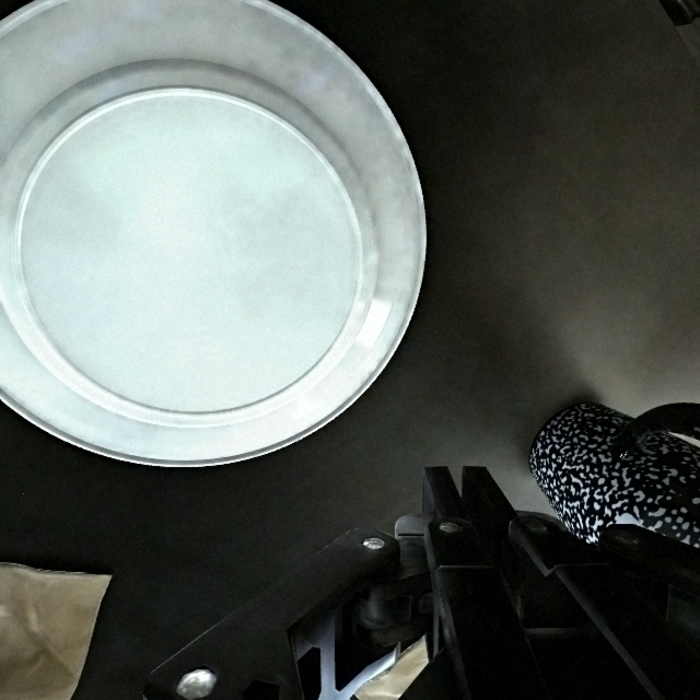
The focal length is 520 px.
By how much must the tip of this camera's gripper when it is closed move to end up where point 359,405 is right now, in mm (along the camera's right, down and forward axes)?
(-28, -19, 92)

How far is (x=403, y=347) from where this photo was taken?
252 mm

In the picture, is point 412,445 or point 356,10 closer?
point 356,10

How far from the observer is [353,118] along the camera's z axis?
19.7cm

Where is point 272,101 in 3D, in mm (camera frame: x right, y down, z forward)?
(-27, -87, 182)

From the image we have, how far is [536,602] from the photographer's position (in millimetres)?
106

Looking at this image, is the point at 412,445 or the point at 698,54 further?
the point at 698,54

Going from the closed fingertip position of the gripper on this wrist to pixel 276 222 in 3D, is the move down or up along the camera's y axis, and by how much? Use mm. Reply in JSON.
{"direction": "up", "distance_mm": 95}

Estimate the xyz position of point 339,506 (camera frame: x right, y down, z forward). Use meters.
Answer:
(-0.006, 0.085, 0.281)

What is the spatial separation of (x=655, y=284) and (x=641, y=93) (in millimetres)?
100

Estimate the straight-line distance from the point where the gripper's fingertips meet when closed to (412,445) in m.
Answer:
0.113

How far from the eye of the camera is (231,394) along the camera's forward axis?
0.724ft

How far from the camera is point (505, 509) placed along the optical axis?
5.30 inches

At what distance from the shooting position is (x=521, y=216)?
0.242m

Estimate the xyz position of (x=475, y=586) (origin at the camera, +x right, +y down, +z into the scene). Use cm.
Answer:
(2.2, 4.1, 9.1)

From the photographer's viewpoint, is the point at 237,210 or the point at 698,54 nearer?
the point at 237,210

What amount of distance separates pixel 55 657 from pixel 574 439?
280 millimetres

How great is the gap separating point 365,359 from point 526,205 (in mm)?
103

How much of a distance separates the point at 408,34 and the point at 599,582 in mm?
193

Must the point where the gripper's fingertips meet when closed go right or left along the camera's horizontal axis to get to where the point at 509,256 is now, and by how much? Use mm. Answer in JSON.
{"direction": "right", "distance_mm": 43}

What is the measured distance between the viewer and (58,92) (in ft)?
0.548

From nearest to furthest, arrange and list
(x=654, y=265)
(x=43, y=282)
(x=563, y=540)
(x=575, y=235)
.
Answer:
(x=563, y=540), (x=43, y=282), (x=575, y=235), (x=654, y=265)

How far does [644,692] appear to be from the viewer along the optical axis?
0.231 feet

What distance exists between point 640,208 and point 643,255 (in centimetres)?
2.6

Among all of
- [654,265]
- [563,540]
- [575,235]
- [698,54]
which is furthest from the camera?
[698,54]

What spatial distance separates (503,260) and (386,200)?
71 millimetres

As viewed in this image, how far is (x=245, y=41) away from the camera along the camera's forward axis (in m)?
0.177
